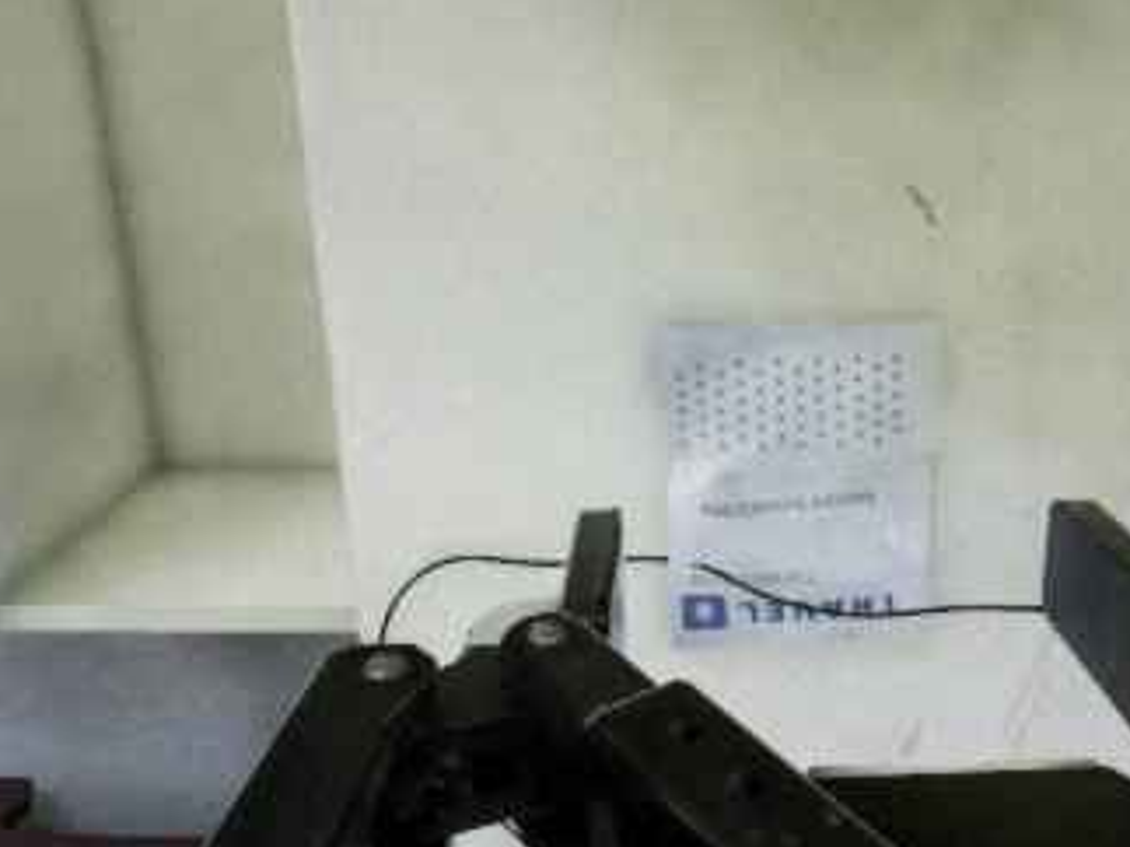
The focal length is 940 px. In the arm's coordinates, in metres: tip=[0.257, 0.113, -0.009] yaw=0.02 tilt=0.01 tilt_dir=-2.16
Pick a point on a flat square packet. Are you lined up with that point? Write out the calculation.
Flat square packet: at (841, 477)
Spot straight below the gripper: (799, 458)
Gap right in the image ~ 0.010 m
Gap up in the image ~ -0.004 m
Image right, in the arm's axes = (cos(yaw), sin(yaw)) = (cos(0.02), sin(0.02)) = (1.000, 0.020)
Image up, in the arm's axes = (-sin(yaw), cos(yaw)) = (-0.020, 1.000)
Move = gap right * image right + gap up * image up = 0.010 * (1.000, 0.020) + (-0.004) * (-0.020, 1.000) = (0.010, -0.004) m
Goal = tip + move = (0.257, 0.113) + (0.010, -0.004) = (0.267, 0.109) m
Distance to move = sqrt(0.010**2 + (-0.004)**2) = 0.011 m
Lined up (within 0.02 m)? 0.011 < 0.02, so yes
